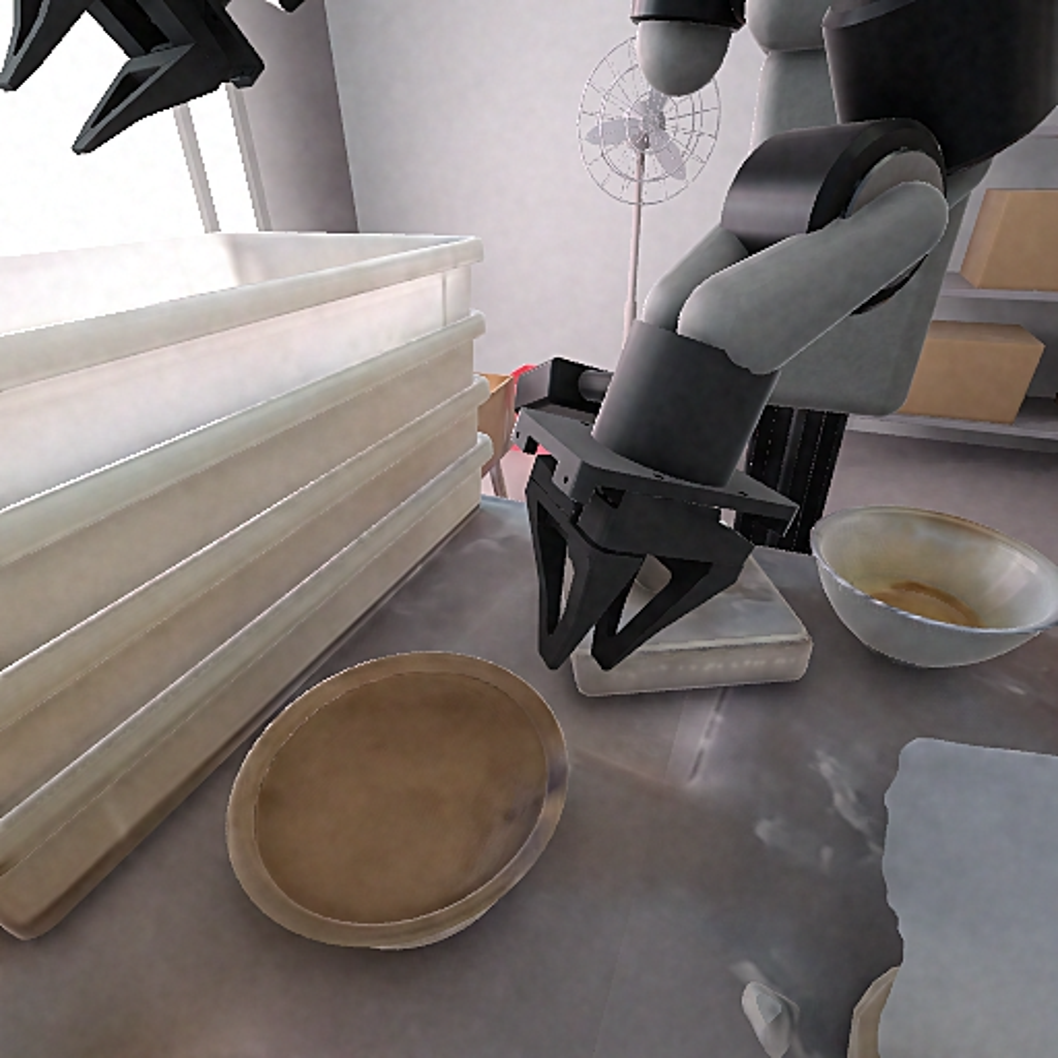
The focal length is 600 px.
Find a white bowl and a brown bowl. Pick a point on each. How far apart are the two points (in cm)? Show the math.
White bowl: pixel (895, 532), depth: about 45.4 cm
Brown bowl: pixel (476, 666), depth: about 33.5 cm
Difference in the image plane: about 31.6 cm
Depth difference = 45.4 - 33.5 = 11.9 cm
Distance = sqrt(difference in the image plane^2 + depth difference^2) = sqrt(31.6^2 + 11.9^2) = 33.8 cm
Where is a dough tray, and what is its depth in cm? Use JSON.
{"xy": [40, 744], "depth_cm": 24.9}
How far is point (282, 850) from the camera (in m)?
0.259
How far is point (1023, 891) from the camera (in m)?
0.196
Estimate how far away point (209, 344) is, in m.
0.284
